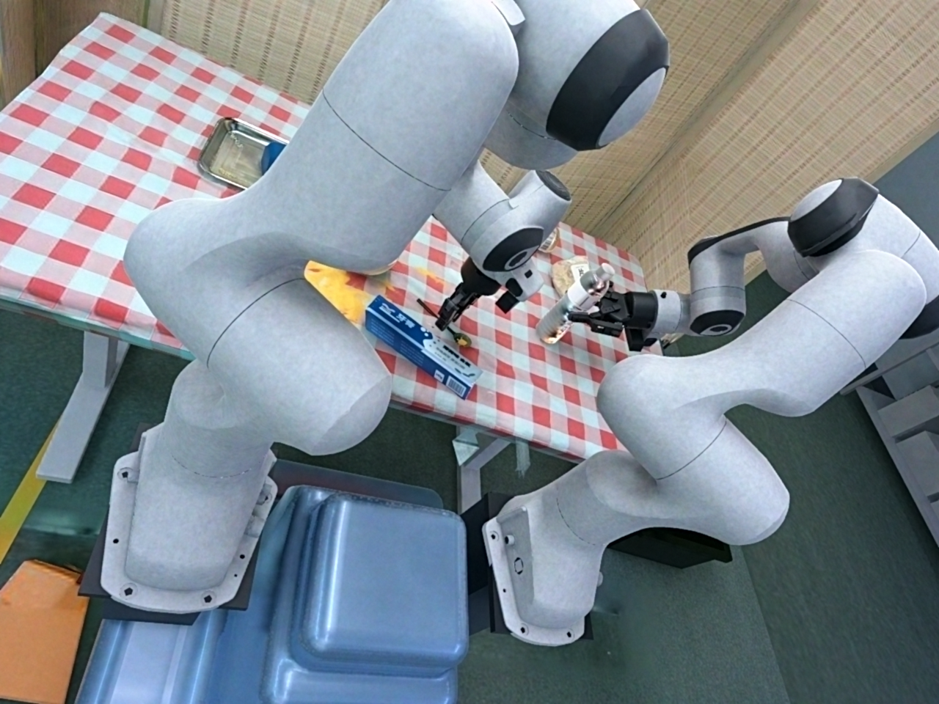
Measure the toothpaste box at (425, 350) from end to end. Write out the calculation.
Real size ~ 22.3 cm
Opposite edges: (366, 307), (473, 385)
Size in the image = sqrt((473 - 366)**2 + (385 - 307)**2) = 132 px
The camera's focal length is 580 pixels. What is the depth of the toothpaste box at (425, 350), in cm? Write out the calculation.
Distance from the camera = focal length * real size / size in the image = 580 * 22.3 / 132 = 98.0 cm
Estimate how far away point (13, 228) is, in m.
0.790
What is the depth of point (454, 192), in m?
0.786
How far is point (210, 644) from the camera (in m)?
0.997
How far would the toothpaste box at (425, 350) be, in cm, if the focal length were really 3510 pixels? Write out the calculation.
Distance from the camera = focal length * real size / size in the image = 3510 * 22.3 / 132 = 593.0 cm
